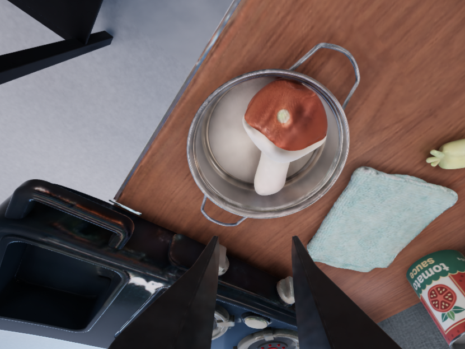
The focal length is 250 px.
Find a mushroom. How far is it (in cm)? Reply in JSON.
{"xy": [289, 130], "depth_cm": 12.8}
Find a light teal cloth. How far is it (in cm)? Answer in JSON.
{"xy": [380, 206], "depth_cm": 21.7}
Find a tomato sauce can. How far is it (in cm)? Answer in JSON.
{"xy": [464, 329], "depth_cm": 23.0}
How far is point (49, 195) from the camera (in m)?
0.15
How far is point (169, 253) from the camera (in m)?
0.20
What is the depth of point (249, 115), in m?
0.14
